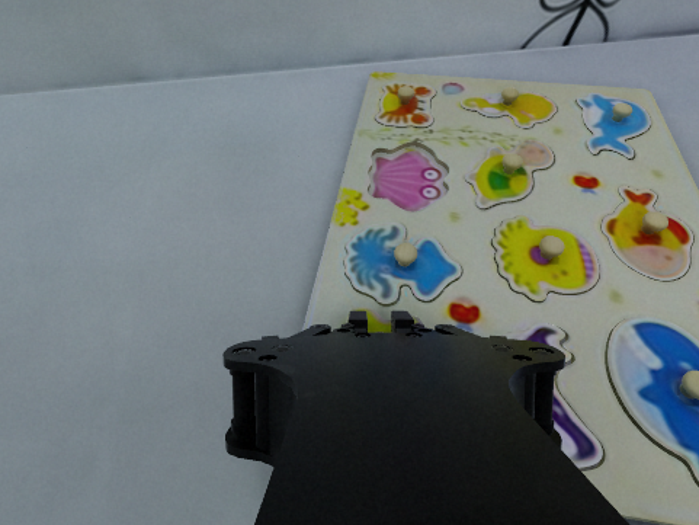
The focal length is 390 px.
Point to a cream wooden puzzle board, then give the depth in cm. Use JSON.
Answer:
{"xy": [394, 181], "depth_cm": 25.9}

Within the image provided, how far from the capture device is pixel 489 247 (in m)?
0.220

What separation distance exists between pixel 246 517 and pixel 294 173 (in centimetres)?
19.7

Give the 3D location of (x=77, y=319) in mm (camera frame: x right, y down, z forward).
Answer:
(-142, 29, 210)

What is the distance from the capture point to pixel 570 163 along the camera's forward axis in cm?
25.8

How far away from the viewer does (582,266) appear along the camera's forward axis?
21.0 cm

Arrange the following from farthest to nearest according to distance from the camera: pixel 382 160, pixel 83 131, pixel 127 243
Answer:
pixel 83 131 → pixel 382 160 → pixel 127 243

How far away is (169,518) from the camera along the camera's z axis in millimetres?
158

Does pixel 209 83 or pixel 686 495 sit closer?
pixel 686 495

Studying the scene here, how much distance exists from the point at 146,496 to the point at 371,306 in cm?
12.5

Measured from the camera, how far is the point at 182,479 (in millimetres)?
166

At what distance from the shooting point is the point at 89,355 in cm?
19.8

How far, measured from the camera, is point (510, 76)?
335 mm

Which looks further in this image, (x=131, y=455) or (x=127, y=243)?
(x=127, y=243)

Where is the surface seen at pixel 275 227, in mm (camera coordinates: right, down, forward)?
(-45, -22, 243)

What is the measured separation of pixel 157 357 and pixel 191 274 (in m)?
0.049

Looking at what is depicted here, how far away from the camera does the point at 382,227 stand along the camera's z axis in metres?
0.230

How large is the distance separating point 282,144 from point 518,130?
171mm
